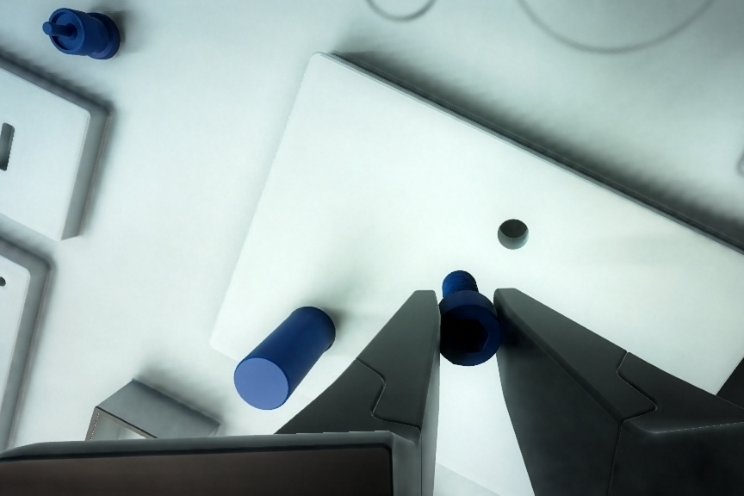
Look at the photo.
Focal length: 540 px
Input: Of the two, the smooth blue cylinder and the small blue bolt, which is closest to the camera? Reply in plain English.
Output: The small blue bolt is in front.
Input: what is distance of the small blue peg to the camera
A rough figure will do. Reply in plain English.
Output: Somewhere near 0.16 m.
